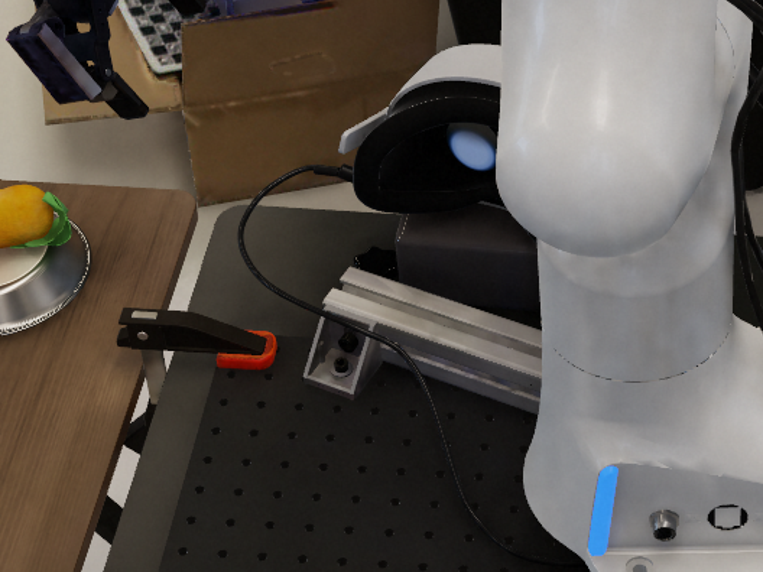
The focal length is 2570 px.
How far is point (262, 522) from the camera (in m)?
1.626
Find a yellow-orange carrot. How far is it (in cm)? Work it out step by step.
Position in the image: (35, 221)
Endpoints: (36, 186), (36, 247)
Size in pixels = 247 - 186 = 61 px
True size: about 4.3 cm
Distance = focal length * true size / size in pixels = 2570 * 4.3 / 61 = 181.2 cm
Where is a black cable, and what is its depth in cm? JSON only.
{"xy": [414, 369], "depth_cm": 163.7}
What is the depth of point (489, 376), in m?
1.696
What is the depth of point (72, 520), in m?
1.653
